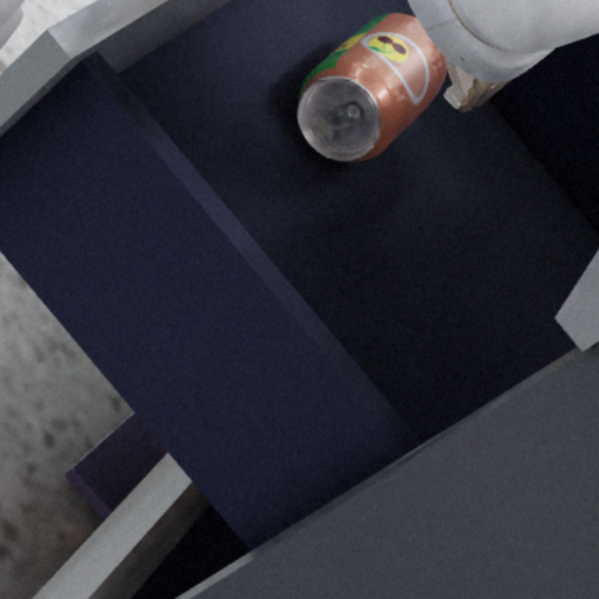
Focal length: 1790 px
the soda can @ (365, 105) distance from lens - 107.7 centimetres
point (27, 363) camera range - 137.1 centimetres
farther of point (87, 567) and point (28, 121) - point (87, 567)
